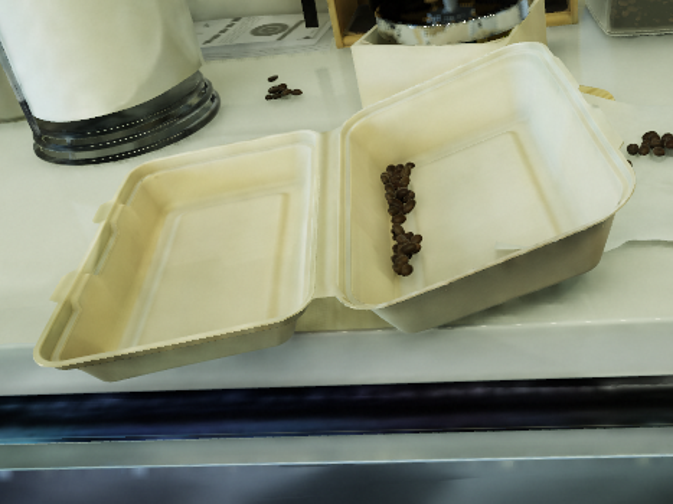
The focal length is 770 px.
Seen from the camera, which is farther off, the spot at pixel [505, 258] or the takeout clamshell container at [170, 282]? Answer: takeout clamshell container at [170, 282]
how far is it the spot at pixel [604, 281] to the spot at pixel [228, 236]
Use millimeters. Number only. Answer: 241
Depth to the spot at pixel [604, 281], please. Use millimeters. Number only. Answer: 400
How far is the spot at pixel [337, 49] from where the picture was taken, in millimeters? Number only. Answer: 810
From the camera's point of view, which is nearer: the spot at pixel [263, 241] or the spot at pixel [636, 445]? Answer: spot at pixel [636, 445]
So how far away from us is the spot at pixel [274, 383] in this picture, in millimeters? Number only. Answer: 445
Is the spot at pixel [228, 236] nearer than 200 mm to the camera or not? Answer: Nope
